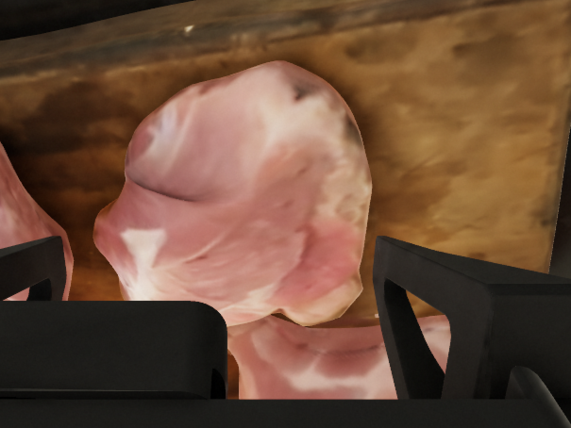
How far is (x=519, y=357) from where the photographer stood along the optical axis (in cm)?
11.6

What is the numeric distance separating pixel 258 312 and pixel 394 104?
10.5cm

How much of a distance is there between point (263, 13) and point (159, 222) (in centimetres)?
7.9

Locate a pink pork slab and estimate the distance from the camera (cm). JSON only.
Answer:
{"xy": [229, 156], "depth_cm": 20.8}

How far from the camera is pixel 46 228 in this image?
252mm

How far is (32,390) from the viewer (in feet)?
0.280

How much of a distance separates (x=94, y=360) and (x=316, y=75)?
14.5cm

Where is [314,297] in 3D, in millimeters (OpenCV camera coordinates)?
(12, 35, 277)

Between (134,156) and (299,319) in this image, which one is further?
(299,319)

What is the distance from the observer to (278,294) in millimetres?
270

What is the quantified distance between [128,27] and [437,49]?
105mm

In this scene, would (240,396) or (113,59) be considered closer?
(113,59)

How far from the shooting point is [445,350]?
303mm

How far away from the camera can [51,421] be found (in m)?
0.082

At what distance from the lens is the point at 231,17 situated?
0.214 meters

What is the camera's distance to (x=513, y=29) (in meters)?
0.215

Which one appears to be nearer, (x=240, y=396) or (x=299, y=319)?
(x=299, y=319)

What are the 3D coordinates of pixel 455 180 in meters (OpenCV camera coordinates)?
(0.065, -0.013, 0.257)
